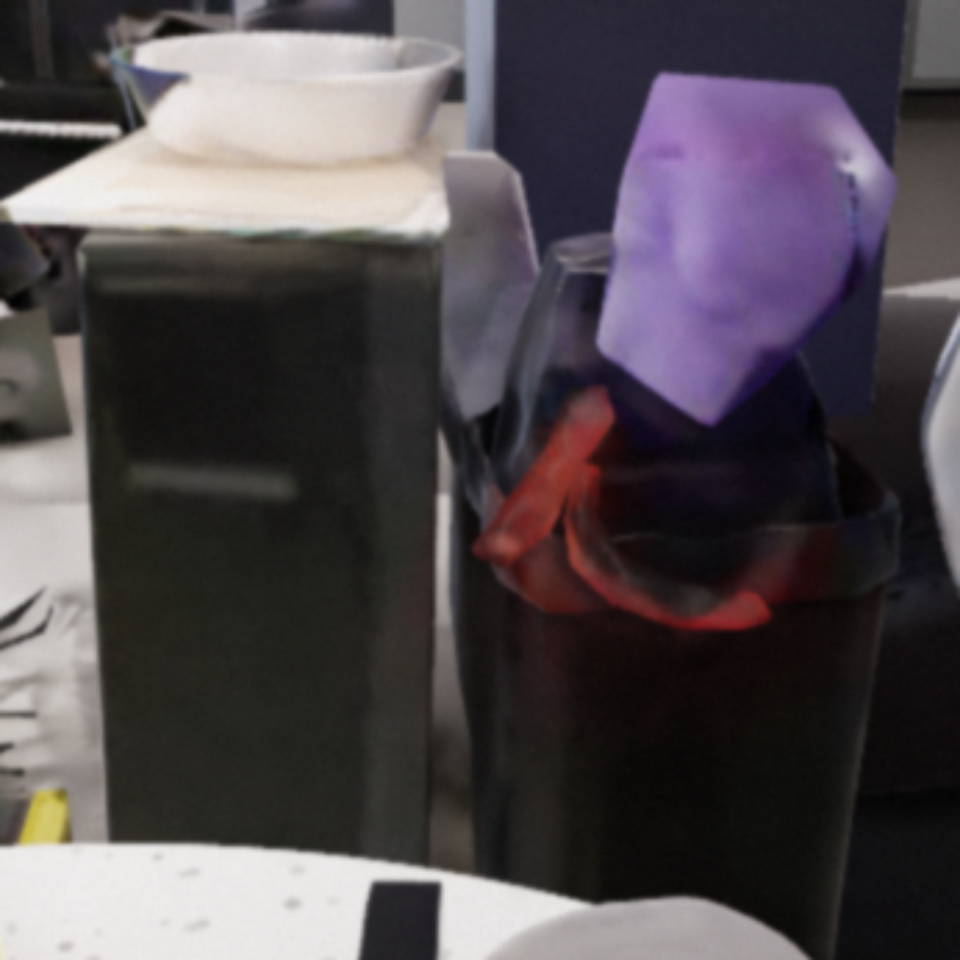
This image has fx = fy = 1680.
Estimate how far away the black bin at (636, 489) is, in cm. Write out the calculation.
True size ≈ 22.6 cm
Opposite edges: (471, 508), (898, 539)
Size in pixels = sqrt((898 - 471)^2 + (539 - 508)^2) = 428 px
Distance from the camera = focal length * true size / size in pixels = 1680 * 22.6 / 428 = 88.7 cm
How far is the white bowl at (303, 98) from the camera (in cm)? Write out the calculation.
True size ≈ 19.2 cm
Opposite edges: (133, 95), (443, 95)
Size in pixels = 443 - 133 = 310 px
Distance from the camera = focal length * true size / size in pixels = 1680 * 19.2 / 310 = 104.1 cm
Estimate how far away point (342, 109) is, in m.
1.007
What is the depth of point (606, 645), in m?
0.868
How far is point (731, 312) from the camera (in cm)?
85.3
